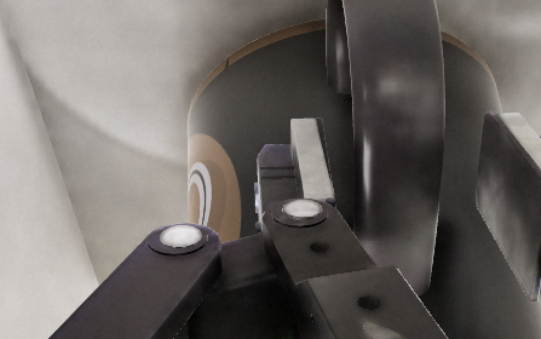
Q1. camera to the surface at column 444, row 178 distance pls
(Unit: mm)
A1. 182 mm

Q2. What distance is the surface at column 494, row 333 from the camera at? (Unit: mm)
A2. 165 mm

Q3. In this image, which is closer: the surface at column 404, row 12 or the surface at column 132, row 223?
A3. the surface at column 404, row 12

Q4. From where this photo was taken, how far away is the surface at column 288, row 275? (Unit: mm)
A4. 110 mm

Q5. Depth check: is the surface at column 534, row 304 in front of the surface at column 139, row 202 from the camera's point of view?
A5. yes

